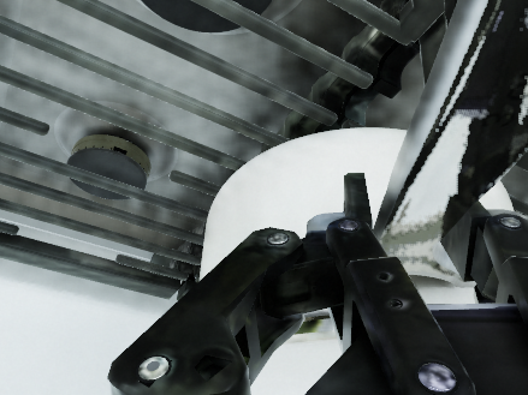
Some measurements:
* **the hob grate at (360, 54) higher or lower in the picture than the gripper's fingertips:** higher
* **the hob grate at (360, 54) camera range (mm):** 273
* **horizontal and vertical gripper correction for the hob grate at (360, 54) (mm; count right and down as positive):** -1, -29
